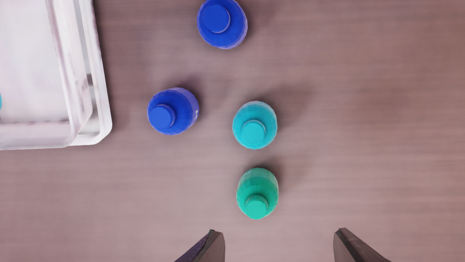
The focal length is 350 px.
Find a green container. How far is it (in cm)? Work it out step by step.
Location: (260, 178)
Opposite edges: (237, 189), (278, 194)
Size in the image = sqrt((278 - 237)^2 + (194 - 189)^2) = 41 px
Actual size ≈ 2.6 cm
Depth = focal length * actual size / size in the image = 350 * 2.6 / 41 = 22.2 cm
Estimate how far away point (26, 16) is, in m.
0.205
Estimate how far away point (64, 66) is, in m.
0.182
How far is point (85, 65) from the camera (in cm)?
21.6
